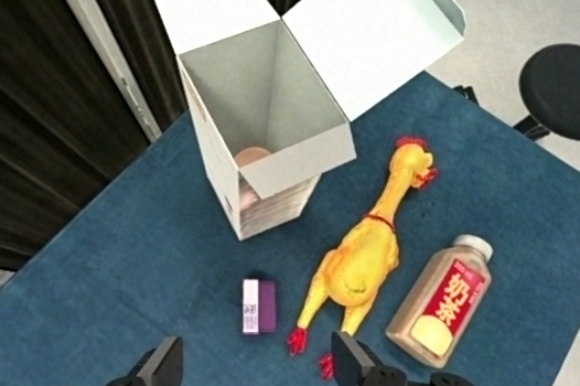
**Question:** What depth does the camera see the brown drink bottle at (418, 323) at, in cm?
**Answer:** 33 cm

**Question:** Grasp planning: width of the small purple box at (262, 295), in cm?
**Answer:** 4 cm

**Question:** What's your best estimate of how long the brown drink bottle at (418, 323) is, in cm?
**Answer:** 15 cm

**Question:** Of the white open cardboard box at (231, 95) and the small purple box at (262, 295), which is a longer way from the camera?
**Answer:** the small purple box

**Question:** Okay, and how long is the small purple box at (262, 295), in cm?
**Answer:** 6 cm

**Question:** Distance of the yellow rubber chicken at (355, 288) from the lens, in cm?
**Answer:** 32 cm

